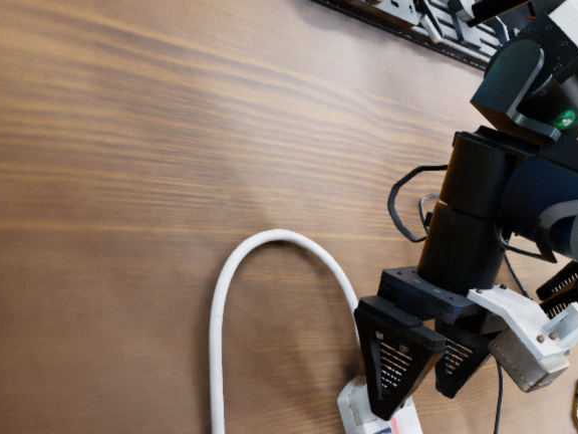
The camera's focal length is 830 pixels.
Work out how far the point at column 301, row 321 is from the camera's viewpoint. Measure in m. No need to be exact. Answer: 0.61 m
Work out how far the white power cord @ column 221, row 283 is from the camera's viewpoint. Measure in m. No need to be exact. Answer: 0.54 m
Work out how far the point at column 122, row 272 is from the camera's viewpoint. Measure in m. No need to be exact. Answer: 0.49 m
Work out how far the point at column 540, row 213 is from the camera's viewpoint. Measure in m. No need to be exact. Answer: 0.52 m
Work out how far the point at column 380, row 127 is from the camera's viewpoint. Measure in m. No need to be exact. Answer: 0.80 m
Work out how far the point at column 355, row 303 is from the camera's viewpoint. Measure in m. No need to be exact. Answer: 0.64 m
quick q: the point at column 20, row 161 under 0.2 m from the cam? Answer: No
